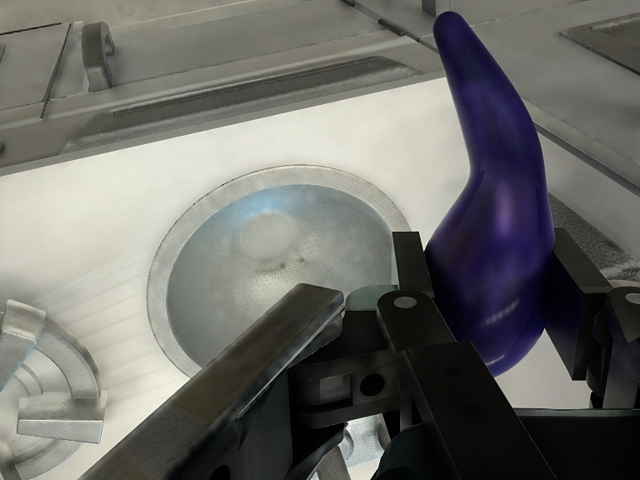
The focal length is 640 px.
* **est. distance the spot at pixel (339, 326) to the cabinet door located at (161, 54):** 41.5cm
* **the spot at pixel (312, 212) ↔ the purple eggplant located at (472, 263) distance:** 28.9cm
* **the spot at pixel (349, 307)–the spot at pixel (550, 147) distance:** 19.4cm
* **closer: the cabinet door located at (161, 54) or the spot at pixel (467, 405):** the spot at pixel (467, 405)
